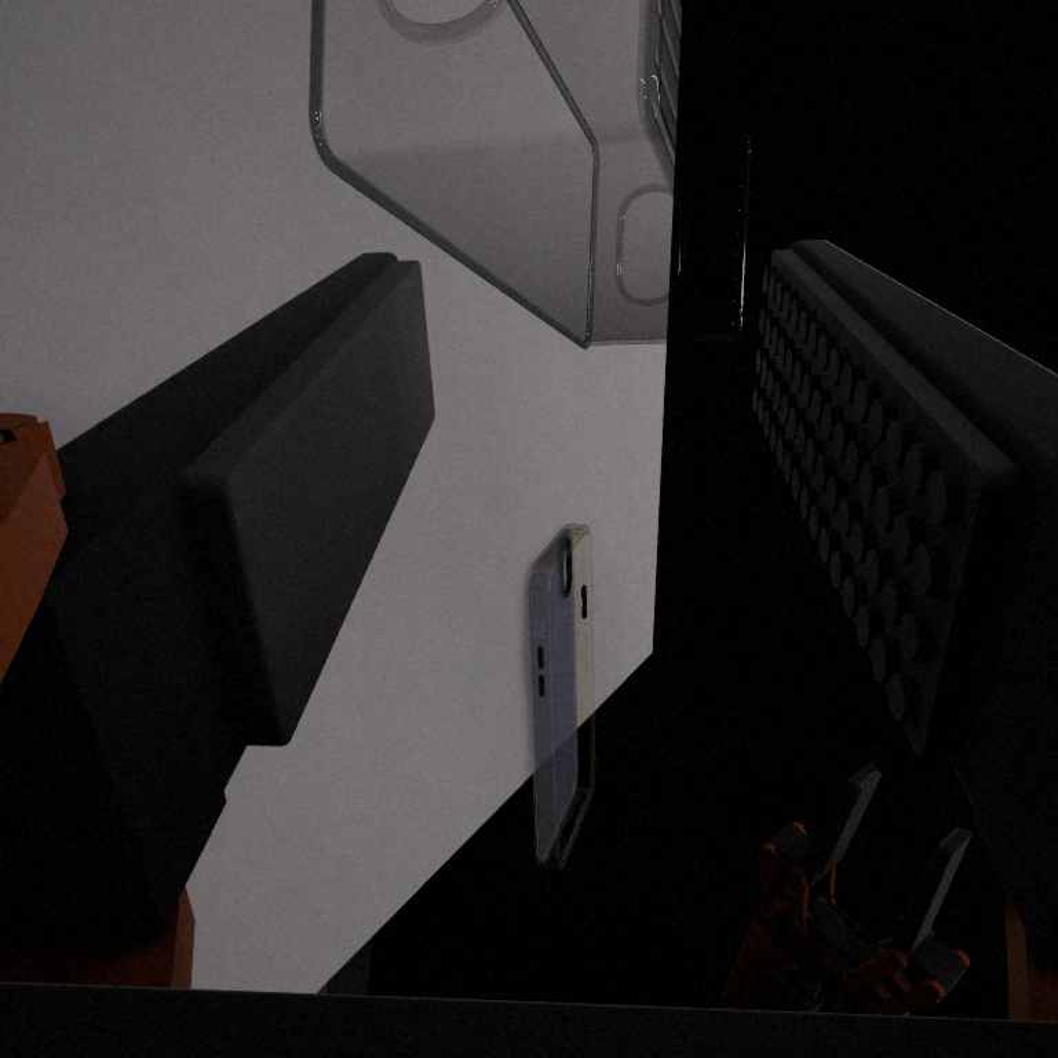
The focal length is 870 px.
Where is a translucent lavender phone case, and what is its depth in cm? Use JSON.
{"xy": [571, 693], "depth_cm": 43.2}
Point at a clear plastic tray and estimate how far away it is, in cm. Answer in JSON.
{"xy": [591, 113], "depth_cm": 17.1}
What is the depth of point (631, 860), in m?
1.65
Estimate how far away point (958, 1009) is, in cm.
144.8
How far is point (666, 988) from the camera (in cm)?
160.1
